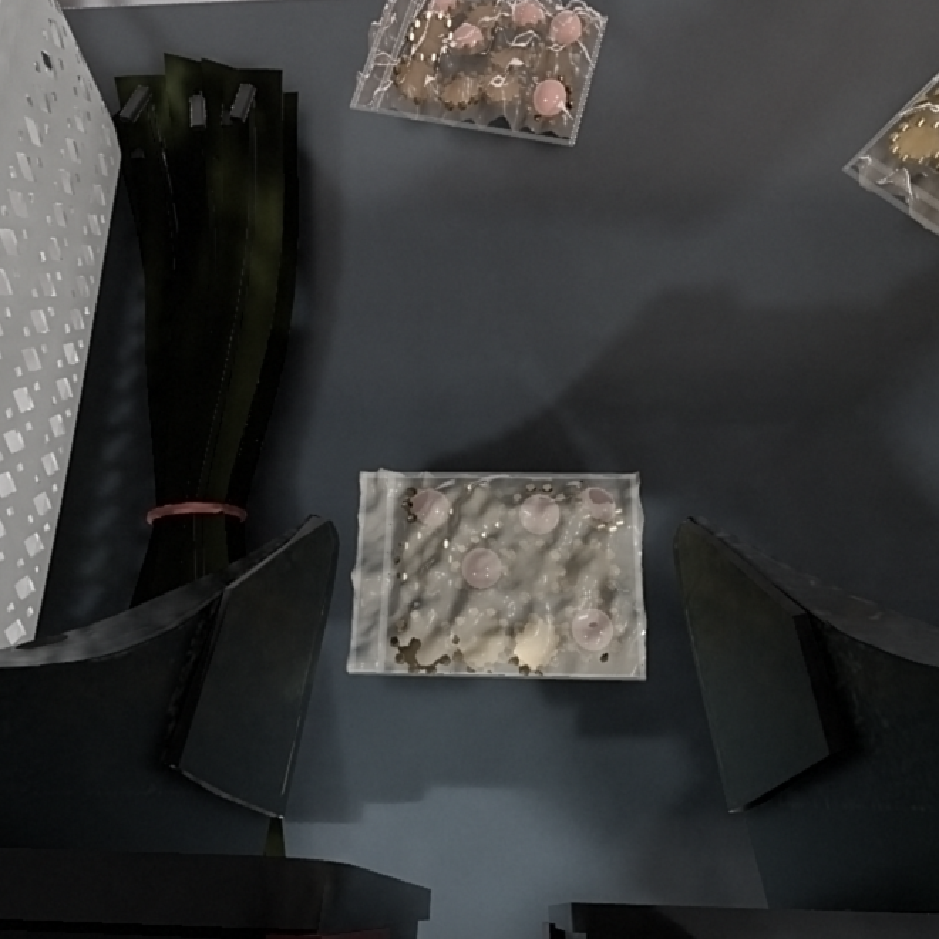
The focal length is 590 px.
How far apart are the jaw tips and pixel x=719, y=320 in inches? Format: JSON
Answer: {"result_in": 4.2}
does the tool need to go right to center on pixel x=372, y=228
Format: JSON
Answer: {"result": false}
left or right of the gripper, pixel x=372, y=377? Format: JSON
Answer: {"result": "left"}
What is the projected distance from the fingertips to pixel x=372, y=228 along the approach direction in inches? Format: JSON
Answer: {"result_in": 4.5}
